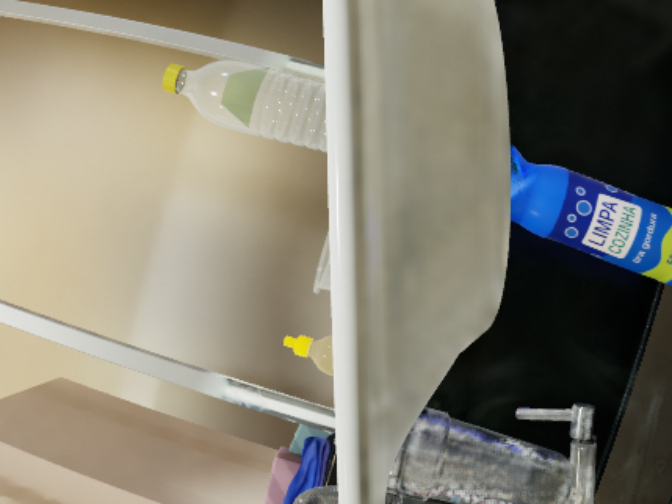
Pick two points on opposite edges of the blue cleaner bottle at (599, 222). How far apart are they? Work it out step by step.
Physical span ≈ 6.2 cm
Endpoints: (588, 253), (613, 186)
Apparent span = √((613 - 588)² + (253 - 186)²) = 72 px
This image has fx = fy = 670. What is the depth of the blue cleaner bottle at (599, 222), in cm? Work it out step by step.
Depth = focal length · physical span / apparent span = 670 · 6.2 / 72 = 57.7 cm
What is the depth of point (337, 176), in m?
0.063
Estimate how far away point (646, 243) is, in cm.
53.6
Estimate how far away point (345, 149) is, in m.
0.062
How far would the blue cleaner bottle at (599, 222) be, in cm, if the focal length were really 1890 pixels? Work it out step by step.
Depth = focal length · physical span / apparent span = 1890 · 6.2 / 72 = 162.8 cm
